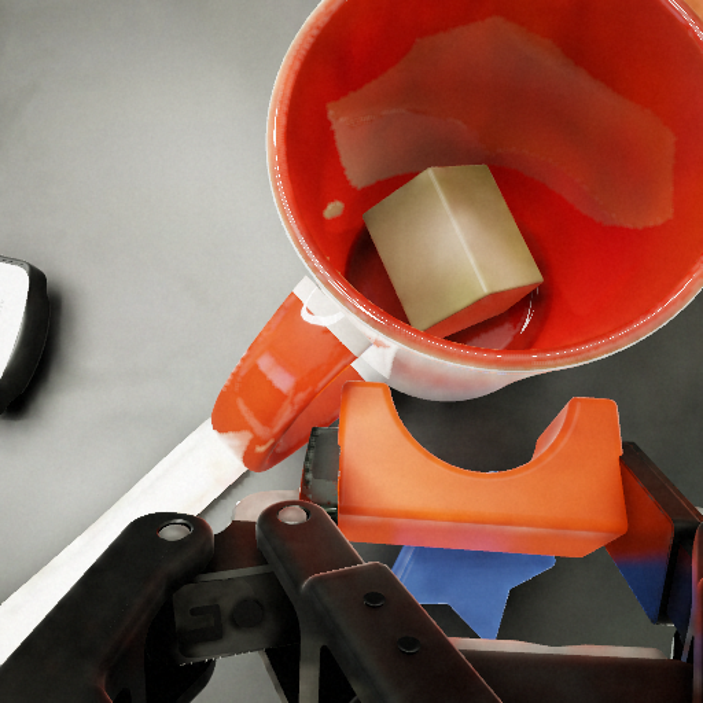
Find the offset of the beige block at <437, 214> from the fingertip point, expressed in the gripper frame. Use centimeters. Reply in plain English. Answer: 0.4 centimeters left, 5.2 centimeters up and 4.8 centimeters forward in the hand's frame.
